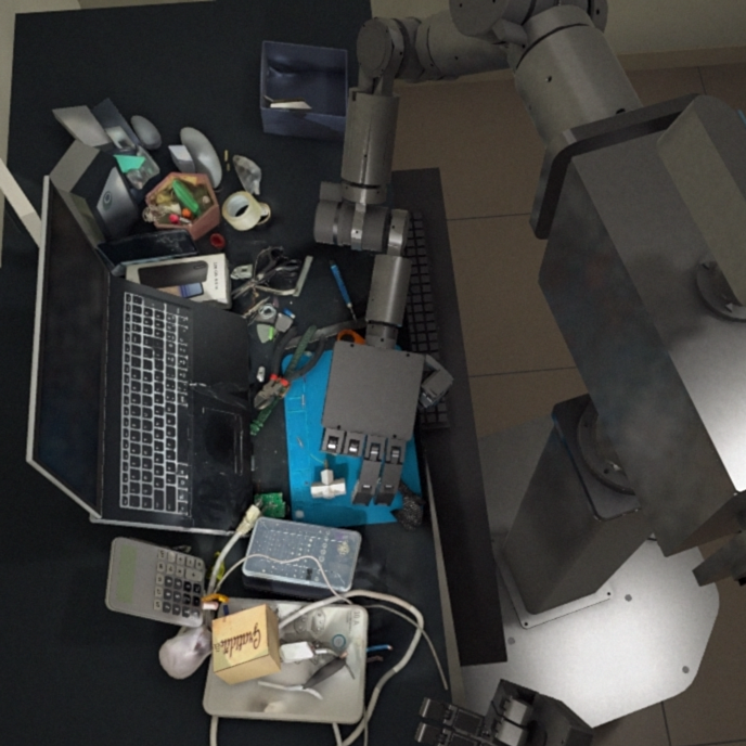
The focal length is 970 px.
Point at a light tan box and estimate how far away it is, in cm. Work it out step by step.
Location: (241, 650)
Edge pixels: (212, 653), (278, 635)
Apparent span = sqrt((278 - 212)^2 + (653 - 635)^2) = 68 px
Real span ≈ 9.2 cm
Depth = focal length * real span / apparent span = 970 * 9.2 / 68 = 131.2 cm
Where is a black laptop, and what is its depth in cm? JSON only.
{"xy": [117, 398], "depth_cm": 137.7}
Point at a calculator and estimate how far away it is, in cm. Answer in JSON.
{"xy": [158, 570], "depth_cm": 133.9}
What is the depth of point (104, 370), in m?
1.363
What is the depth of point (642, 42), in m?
2.648
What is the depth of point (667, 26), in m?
2.601
